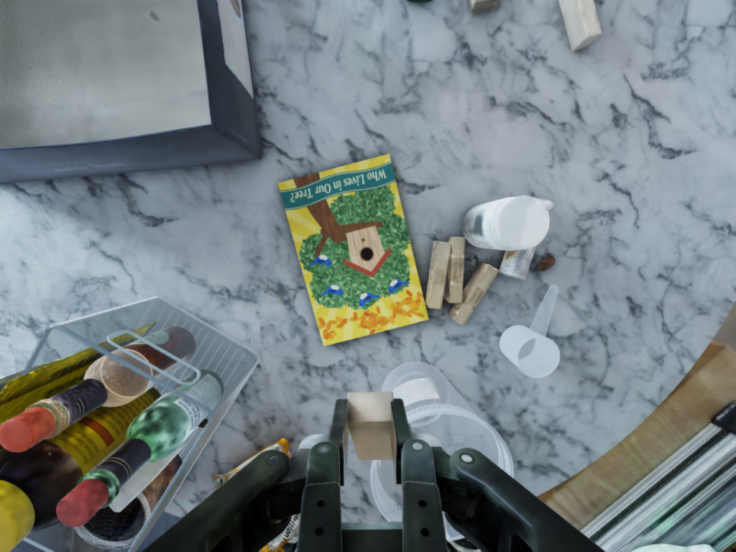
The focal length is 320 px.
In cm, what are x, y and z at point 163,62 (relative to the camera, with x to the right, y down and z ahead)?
(-22.0, -23.1, 34.0)

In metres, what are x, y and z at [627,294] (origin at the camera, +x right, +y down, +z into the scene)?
(0.313, 0.022, 0.382)

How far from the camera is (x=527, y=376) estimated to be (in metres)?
0.394

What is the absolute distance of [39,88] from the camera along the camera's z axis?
34.3 centimetres

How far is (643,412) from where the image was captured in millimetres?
401

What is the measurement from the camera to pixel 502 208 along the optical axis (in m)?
0.273

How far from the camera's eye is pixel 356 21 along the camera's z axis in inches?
13.39

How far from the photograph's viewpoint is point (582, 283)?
37.9 cm

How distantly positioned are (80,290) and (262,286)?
214mm

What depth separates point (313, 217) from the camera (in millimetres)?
357

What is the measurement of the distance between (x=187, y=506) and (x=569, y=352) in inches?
20.72

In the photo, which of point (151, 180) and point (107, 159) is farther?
point (151, 180)

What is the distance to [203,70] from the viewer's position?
0.341 meters

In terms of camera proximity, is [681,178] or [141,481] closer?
[141,481]

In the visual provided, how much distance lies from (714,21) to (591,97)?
150 millimetres

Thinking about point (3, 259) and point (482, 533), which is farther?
point (3, 259)

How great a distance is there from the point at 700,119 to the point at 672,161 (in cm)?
5.3
